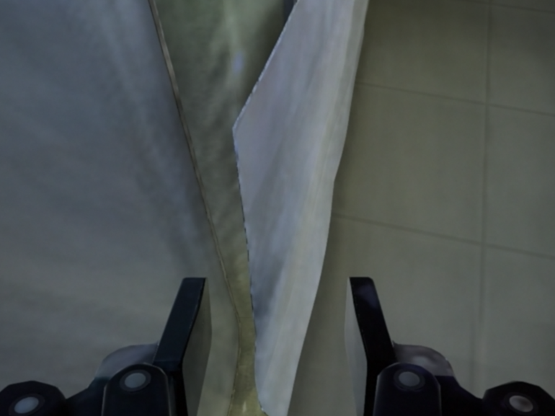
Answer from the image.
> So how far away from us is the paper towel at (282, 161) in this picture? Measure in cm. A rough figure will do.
roughly 13 centimetres
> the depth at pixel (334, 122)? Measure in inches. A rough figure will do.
roughly 10 inches
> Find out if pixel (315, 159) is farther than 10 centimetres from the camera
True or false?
true
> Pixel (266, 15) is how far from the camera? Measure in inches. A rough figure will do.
roughly 4 inches
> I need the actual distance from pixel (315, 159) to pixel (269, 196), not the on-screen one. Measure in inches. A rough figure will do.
roughly 3 inches
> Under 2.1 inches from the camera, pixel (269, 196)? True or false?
false
